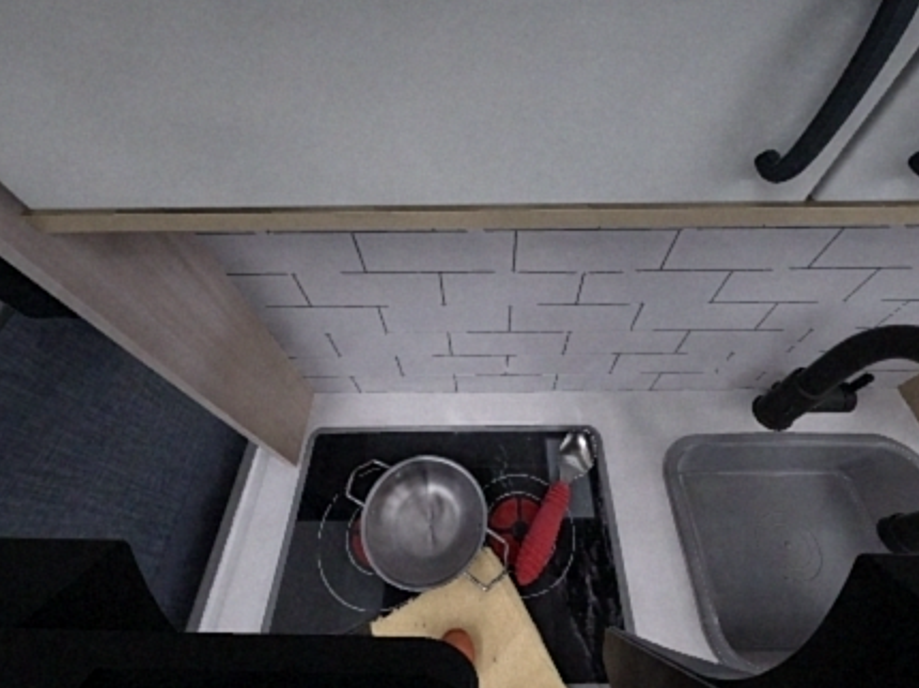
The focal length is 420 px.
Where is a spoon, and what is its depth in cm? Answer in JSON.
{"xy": [575, 451], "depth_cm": 39.0}
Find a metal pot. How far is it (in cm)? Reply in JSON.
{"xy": [424, 530], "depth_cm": 35.4}
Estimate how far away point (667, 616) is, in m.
0.32
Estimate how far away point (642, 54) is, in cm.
11.7
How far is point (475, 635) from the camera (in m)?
0.31
